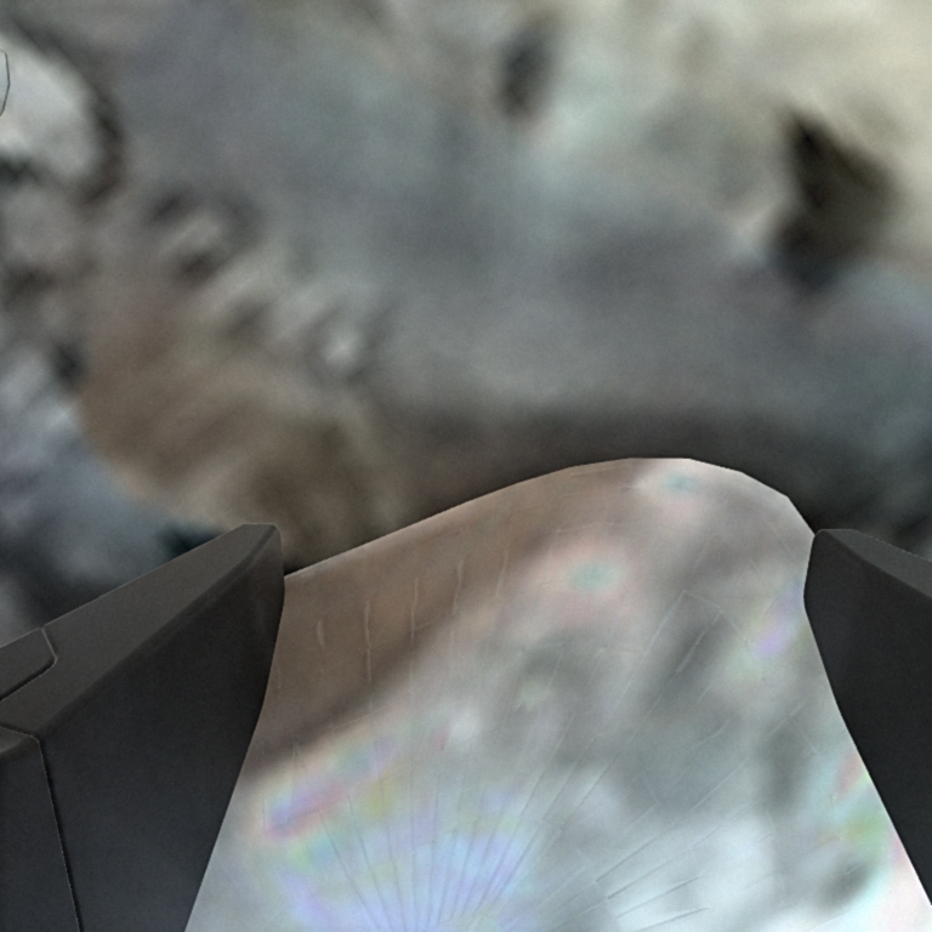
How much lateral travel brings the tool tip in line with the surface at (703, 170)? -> 0.023m to the right.
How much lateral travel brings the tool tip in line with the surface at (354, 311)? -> 0.025m to the left.
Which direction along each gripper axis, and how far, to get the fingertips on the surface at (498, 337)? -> 0.005m to the left, then 0.022m up, then 0.026m forward.
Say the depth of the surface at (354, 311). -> Approx. 0.128m.
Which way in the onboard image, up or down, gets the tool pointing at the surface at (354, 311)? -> Up.
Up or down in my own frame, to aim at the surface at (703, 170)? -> Up.
